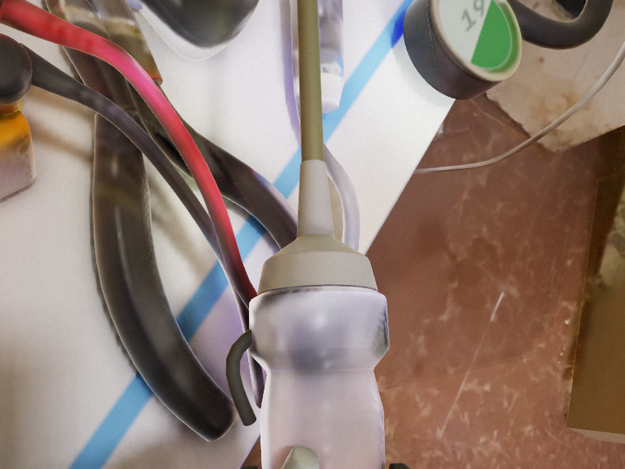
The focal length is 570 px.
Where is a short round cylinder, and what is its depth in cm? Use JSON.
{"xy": [465, 50], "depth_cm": 22.5}
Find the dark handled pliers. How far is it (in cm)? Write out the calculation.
Pixel: (146, 318)
Opposite edges: (94, 147), (200, 436)
Span in pixels = sqrt((200 - 94)^2 + (436 - 147)^2) = 308 px
Physical span ≈ 9.0 cm
Depth = focal length * physical span / span in pixels = 570 * 9.0 / 308 = 16.7 cm
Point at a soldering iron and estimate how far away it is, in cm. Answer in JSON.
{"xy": [323, 403], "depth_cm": 10.0}
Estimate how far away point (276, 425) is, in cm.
10.2
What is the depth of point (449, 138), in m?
1.328
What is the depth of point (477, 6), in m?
0.234
